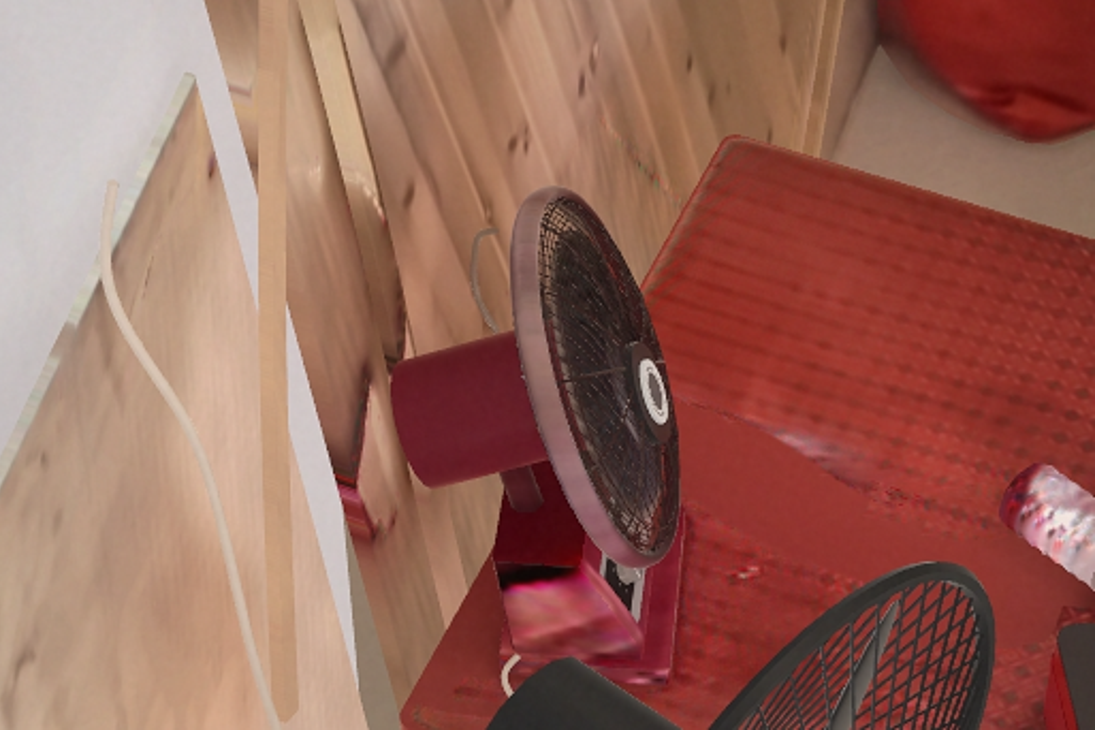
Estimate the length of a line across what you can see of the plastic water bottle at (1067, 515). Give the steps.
Real size ≈ 6.0 cm
Edges: (1041, 551), (1085, 491)
Size in pixels = √((1085 - 1041)² + (551 - 491)²) = 74 px
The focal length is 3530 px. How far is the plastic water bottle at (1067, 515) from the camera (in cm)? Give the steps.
Distance = focal length · real size / size in pixels = 3530 · 6.0 / 74 = 286.2 cm
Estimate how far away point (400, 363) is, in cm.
271.8
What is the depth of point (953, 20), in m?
4.170
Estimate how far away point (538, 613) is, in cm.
278.8
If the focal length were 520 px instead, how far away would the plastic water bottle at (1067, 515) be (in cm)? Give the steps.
Distance = focal length · real size / size in pixels = 520 · 6.0 / 74 = 42.2 cm
